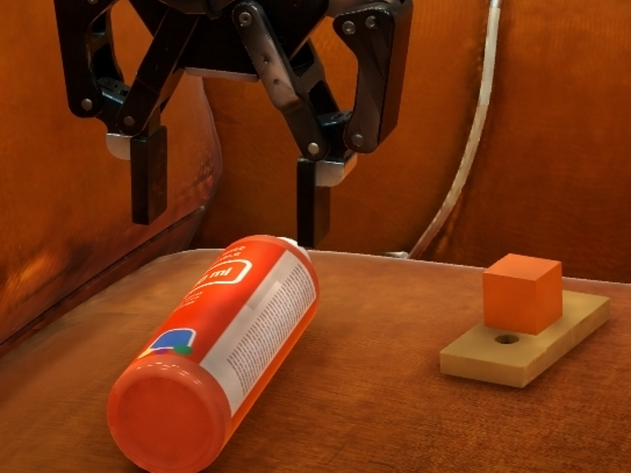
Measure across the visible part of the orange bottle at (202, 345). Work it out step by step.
Actual size ≈ 4.8 cm
Endpoints: (167, 319), (262, 390)
Apparent size = sqrt((262 - 167)^2 + (390 - 319)^2) = 119 px
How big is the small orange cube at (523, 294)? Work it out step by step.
Actual size ≈ 3.5 cm
Endpoints: (483, 294), (562, 294)
Apparent size = 562 - 483 = 79 px
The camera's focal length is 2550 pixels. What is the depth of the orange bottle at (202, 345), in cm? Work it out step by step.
Depth = focal length * actual size / apparent size = 2550 * 4.8 / 119 = 102.9 cm
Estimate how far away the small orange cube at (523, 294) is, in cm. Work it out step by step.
Depth = focal length * actual size / apparent size = 2550 * 3.5 / 79 = 113.0 cm
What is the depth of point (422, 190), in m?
1.243
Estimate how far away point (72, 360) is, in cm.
112.5
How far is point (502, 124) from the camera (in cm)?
121.8
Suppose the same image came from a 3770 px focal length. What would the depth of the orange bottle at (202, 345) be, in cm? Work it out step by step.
Depth = focal length * actual size / apparent size = 3770 * 4.8 / 119 = 152.1 cm
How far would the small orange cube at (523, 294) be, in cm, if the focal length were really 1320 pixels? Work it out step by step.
Depth = focal length * actual size / apparent size = 1320 * 3.5 / 79 = 58.5 cm
